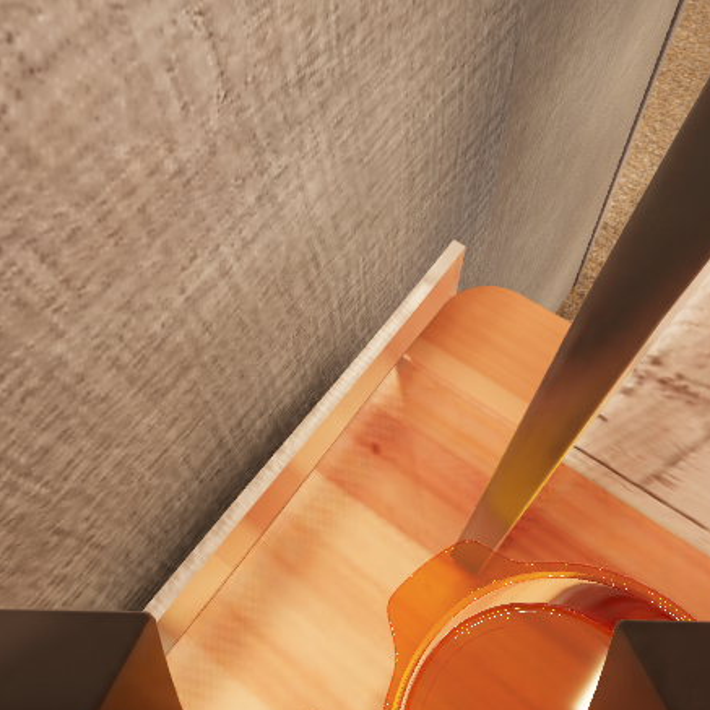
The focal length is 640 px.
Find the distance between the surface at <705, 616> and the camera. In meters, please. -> 0.177 meters.
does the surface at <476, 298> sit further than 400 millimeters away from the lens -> No.
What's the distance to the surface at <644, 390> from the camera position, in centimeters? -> 14.5 centimeters.
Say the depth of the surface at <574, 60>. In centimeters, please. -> 35.0 centimeters.
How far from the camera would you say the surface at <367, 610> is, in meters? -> 0.180 meters.
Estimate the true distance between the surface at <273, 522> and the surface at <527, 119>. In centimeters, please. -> 24.8 centimeters.
